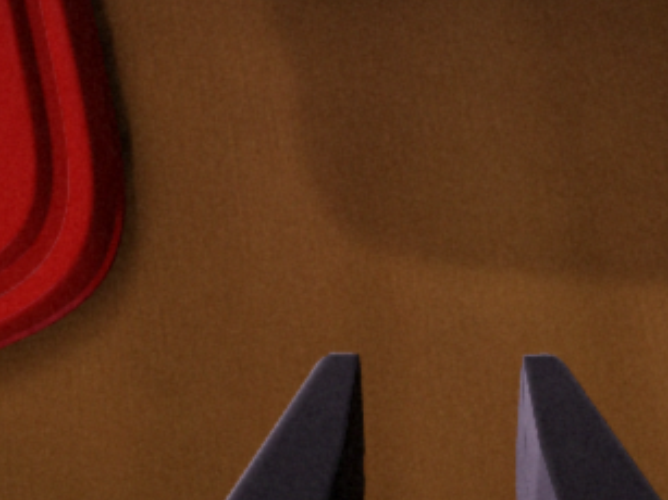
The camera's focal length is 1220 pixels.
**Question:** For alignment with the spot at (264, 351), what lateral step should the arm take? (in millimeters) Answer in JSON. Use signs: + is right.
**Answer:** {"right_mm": -33}

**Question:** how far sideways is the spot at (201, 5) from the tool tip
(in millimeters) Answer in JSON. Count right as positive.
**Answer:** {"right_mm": -49}

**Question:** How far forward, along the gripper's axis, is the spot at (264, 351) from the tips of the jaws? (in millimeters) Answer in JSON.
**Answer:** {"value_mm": 100}

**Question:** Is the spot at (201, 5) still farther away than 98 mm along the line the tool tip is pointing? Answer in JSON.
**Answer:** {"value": true}

